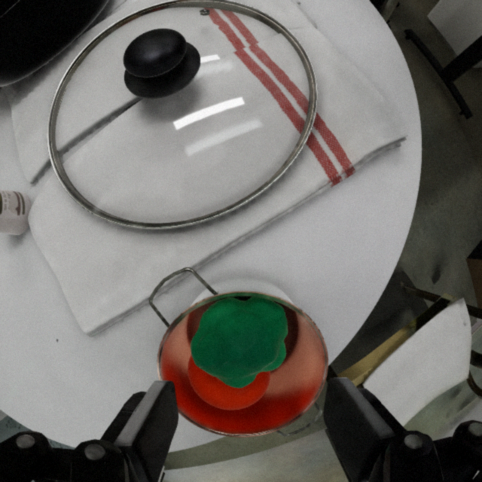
the point at (69, 362) vs the clear glass lid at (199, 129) nearest fingers	clear glass lid
the point at (117, 406) distance from lens (mm)	184
the point at (117, 406) sideways correction (mm; positive means left)	123
required lateral move for the point at (131, 350)	left
Image up/down needed from the gripper's centerline for the point at (117, 406)	down
